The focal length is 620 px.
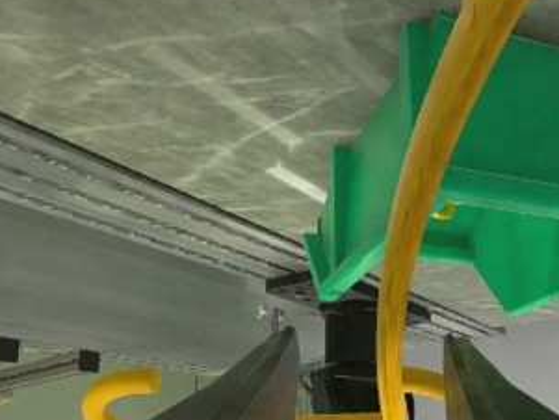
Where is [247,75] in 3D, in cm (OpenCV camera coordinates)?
(-1.1, -5.6, 28.5)

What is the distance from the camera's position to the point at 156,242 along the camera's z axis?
0.492m

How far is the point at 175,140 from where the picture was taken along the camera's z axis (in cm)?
34.2

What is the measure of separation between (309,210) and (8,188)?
18.3 centimetres

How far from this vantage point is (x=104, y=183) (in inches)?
15.65

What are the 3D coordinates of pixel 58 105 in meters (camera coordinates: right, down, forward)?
(-0.097, -0.045, 0.319)

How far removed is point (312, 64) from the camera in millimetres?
274

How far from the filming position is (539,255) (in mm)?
310

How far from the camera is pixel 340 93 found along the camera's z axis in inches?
11.51

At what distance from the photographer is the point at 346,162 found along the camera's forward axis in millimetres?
329

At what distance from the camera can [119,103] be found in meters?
0.314

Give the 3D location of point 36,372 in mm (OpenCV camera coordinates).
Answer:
(-351, 246, 974)

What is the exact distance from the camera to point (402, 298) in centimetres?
12.2
